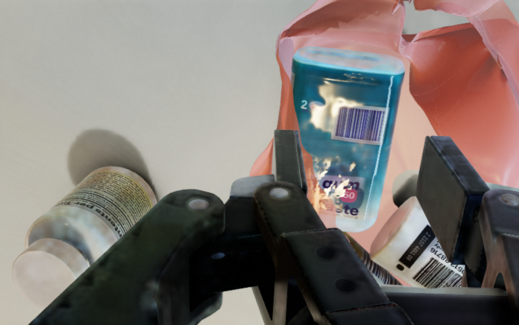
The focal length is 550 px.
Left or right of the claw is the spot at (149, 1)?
left
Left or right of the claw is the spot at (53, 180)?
left
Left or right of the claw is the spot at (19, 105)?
left
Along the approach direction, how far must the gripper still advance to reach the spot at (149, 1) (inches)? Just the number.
6.7
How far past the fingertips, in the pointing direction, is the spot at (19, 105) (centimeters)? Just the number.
18.6
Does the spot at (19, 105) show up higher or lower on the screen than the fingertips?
higher
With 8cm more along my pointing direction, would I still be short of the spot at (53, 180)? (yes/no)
yes
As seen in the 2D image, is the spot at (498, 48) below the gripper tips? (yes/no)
no
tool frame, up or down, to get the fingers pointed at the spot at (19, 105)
down
